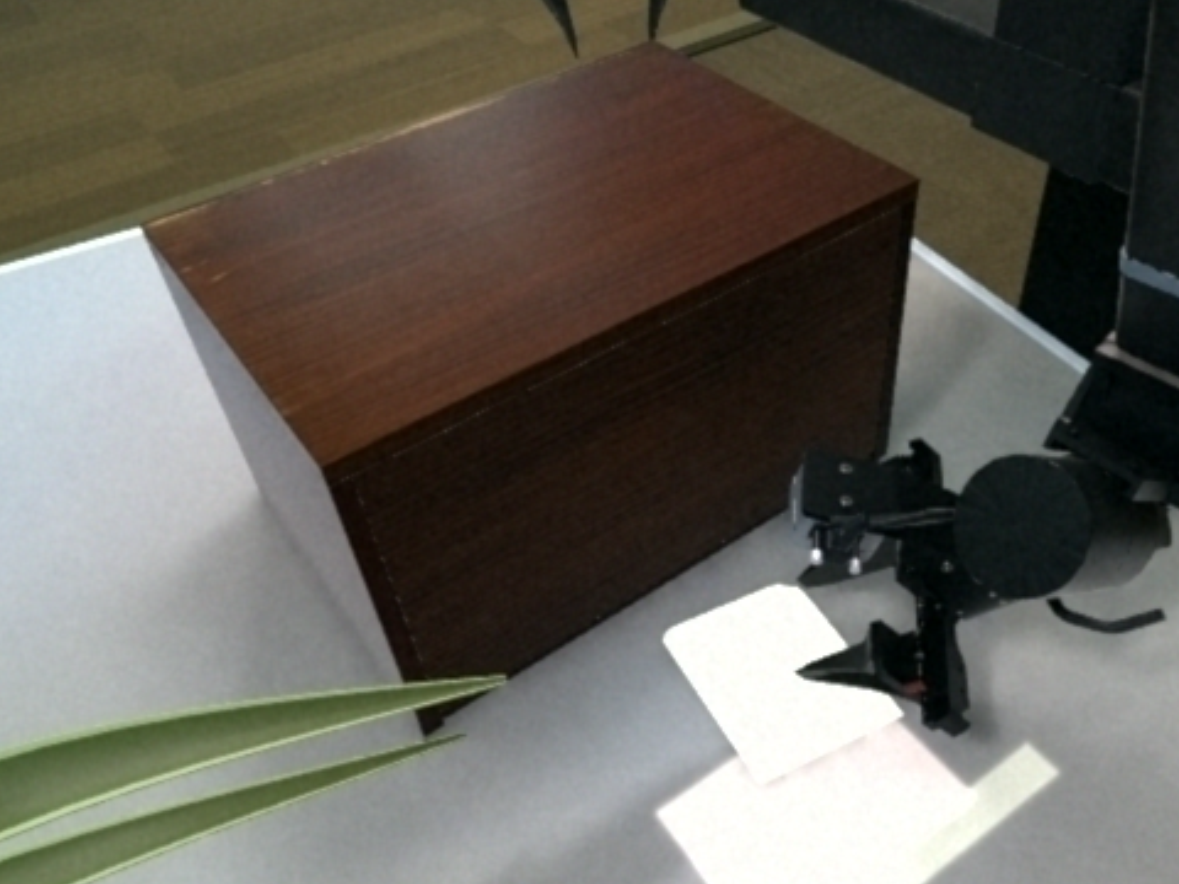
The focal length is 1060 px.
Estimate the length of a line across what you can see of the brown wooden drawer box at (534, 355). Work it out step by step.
Actual size ≈ 40.2 cm
Edge pixels: (255, 482), (920, 182)
Size in the image = √((920 − 255)² + (482 − 182)²) = 730 px
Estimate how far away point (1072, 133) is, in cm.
77.4
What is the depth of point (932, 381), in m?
0.786
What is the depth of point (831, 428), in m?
0.671
